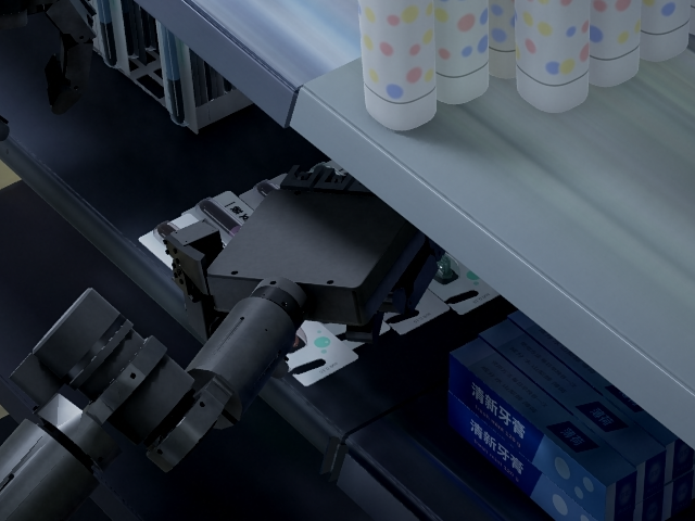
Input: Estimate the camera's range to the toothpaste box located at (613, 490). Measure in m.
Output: Maybe 1.91 metres.
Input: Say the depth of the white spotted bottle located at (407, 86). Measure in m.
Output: That's 1.76 metres.
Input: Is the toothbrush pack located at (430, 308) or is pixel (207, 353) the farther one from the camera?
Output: It would be the toothbrush pack located at (430, 308).
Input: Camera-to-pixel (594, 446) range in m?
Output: Maybe 1.94 metres.
